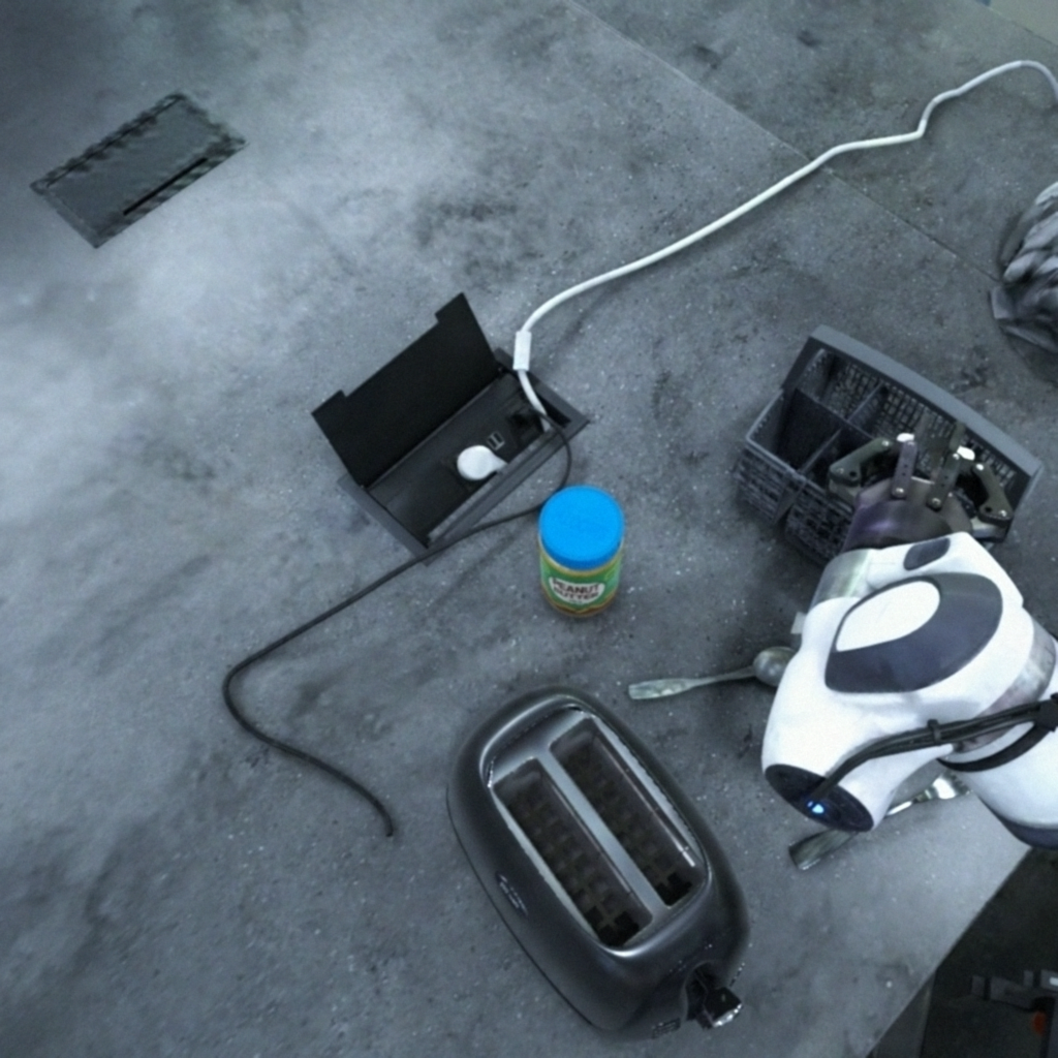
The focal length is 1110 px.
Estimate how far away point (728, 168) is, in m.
1.29
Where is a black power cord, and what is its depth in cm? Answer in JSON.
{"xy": [524, 414], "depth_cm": 115.0}
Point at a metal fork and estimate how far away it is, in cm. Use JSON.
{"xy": [805, 859], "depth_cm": 93.6}
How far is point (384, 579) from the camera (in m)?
1.03
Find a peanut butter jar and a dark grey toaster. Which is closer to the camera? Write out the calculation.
Peanut butter jar: pixel (586, 590), depth ≈ 98.4 cm
Dark grey toaster: pixel (537, 819), depth ≈ 84.6 cm
Depths: 84.6 < 98.4
Answer: dark grey toaster
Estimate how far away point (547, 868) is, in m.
0.77
